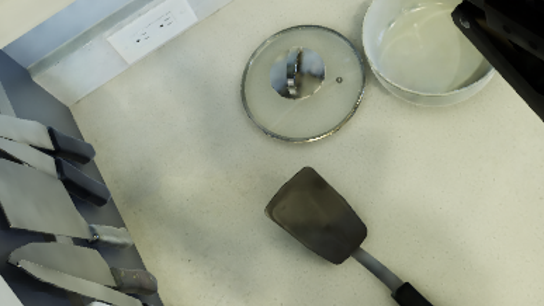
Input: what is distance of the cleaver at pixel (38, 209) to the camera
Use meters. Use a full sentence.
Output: In camera coordinates, the cleaver at pixel (38, 209) has a depth of 0.603 metres.
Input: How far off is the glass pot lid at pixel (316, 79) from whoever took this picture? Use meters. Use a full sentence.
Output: From the viewpoint of this photo, the glass pot lid at pixel (316, 79) is 0.874 metres away.
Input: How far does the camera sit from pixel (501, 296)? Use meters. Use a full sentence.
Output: The depth at pixel (501, 296) is 0.775 metres.
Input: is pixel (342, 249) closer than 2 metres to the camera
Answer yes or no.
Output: yes
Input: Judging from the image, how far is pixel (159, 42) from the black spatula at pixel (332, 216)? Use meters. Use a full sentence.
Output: Measured in 3D, the distance from pixel (159, 42) to the black spatula at pixel (332, 216) is 0.368 metres.
